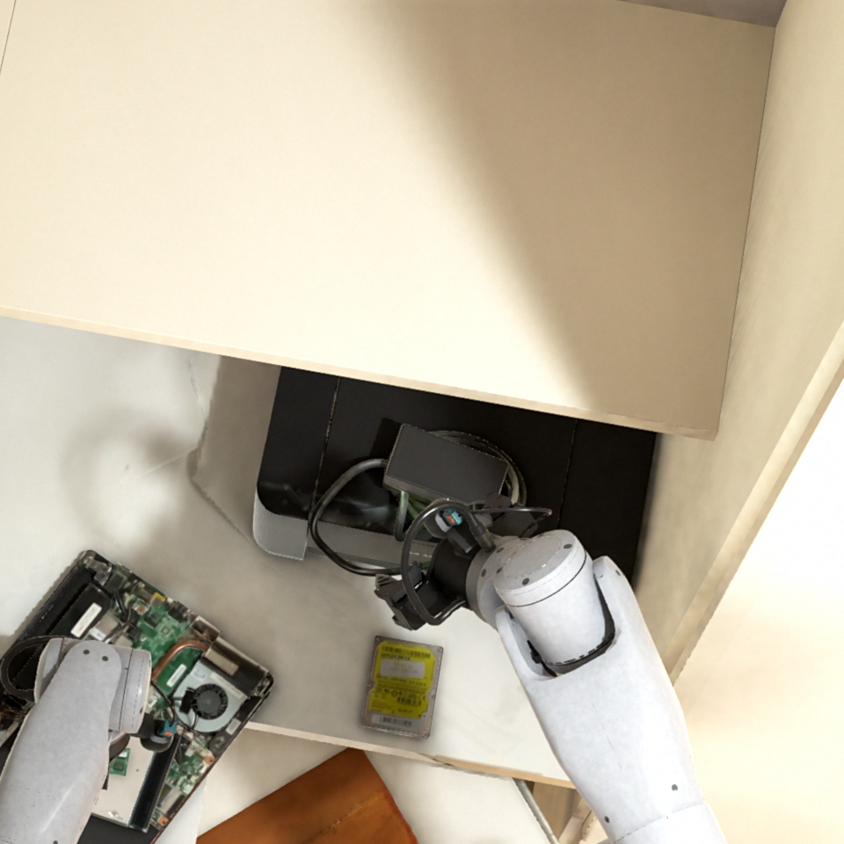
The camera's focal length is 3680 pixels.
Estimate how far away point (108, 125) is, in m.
3.157
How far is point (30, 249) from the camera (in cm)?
311.7
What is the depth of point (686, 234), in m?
3.148
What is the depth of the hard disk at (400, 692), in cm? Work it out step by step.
Physical span ≈ 9.6 cm
Opposite edges: (394, 733), (409, 640)
Span in pixels = √((409 - 394)² + (733 - 640)²) = 94 px
Depth = focal length · physical span / span in pixels = 3680 · 9.6 / 94 = 375.8 cm
